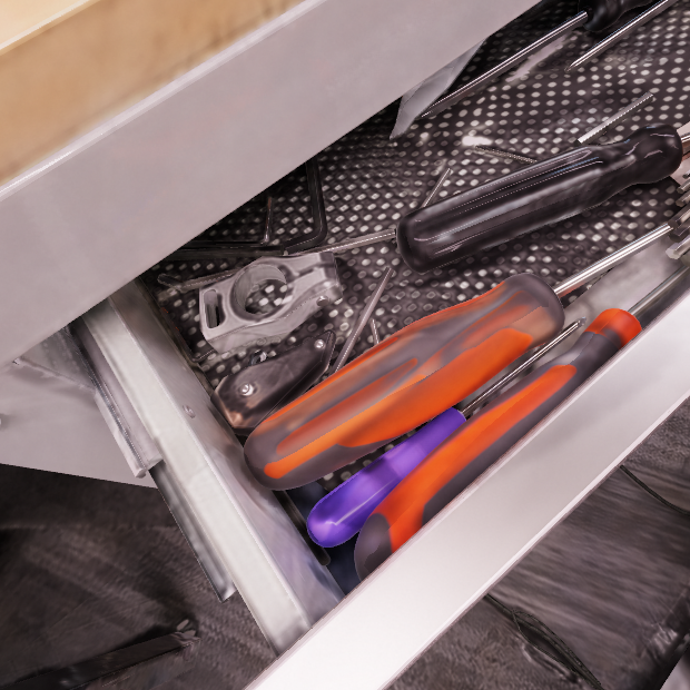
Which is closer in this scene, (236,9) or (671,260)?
(236,9)

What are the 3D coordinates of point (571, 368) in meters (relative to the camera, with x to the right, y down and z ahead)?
(0.071, 0.007, 0.143)

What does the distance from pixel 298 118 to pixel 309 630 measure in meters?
0.121

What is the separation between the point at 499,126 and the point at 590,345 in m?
0.115

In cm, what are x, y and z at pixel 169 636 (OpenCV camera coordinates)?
(-28.3, 47.9, 85.3)

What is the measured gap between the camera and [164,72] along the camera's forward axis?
0.329 feet

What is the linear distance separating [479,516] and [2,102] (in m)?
0.120

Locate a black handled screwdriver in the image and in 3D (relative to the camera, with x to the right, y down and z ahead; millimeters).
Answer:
(530, 196), at (67, -54, 163)

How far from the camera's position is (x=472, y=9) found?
131mm

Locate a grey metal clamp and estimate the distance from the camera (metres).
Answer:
(237, 324), 0.178 metres

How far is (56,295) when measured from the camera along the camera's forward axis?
125 mm

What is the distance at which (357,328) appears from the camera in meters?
0.179

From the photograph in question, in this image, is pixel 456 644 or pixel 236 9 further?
pixel 456 644

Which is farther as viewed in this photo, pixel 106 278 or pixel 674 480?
pixel 674 480

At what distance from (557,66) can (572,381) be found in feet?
0.536

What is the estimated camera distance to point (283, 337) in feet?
0.619

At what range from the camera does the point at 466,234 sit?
6.60 inches

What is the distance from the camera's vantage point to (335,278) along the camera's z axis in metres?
0.180

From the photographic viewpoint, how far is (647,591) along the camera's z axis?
2.466 feet
